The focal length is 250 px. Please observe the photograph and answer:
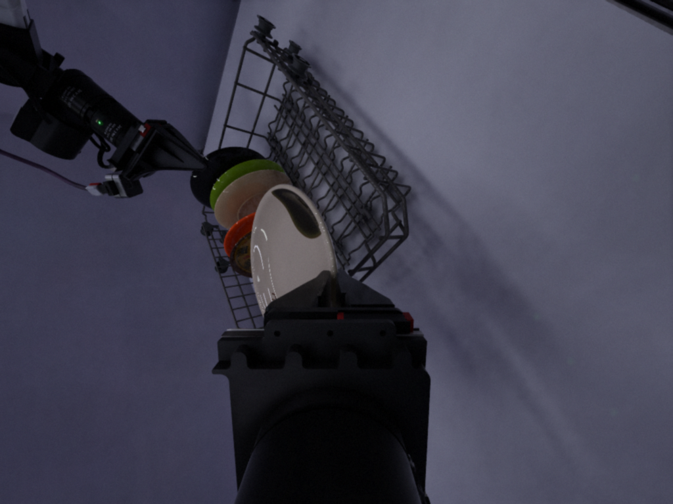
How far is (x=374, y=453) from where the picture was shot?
6.9 cm

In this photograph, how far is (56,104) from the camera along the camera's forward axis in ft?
1.218

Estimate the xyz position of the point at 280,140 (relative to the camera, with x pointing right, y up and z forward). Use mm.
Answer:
(-113, 224, 503)

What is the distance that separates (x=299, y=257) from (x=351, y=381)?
15.4 cm

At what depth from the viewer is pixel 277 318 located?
10.5 cm

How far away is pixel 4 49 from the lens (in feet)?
0.928

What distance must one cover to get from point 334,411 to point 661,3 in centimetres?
35.9

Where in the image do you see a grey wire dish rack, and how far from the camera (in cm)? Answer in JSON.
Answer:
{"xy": [296, 62], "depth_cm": 32.9}

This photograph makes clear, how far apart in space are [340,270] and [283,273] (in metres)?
0.099

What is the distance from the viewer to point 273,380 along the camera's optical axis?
0.091m

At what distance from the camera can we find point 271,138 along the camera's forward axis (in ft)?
1.740

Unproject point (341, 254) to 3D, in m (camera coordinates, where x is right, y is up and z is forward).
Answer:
(0.008, -0.004, 0.402)

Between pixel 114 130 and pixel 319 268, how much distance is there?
15.81 inches

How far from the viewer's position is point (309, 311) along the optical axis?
10.5 centimetres

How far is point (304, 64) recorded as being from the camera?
12.90 inches

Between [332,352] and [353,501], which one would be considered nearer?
[353,501]
